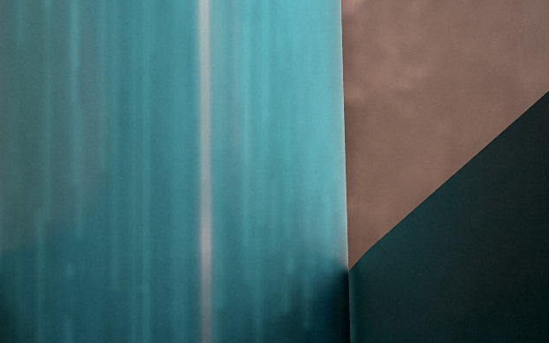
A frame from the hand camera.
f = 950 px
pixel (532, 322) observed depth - 1.7 inches.
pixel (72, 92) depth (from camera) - 2.9 inches.
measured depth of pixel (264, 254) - 3.0 inches.
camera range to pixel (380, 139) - 4.5 inches.
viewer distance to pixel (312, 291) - 3.1 inches.
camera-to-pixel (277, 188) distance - 3.0 inches.
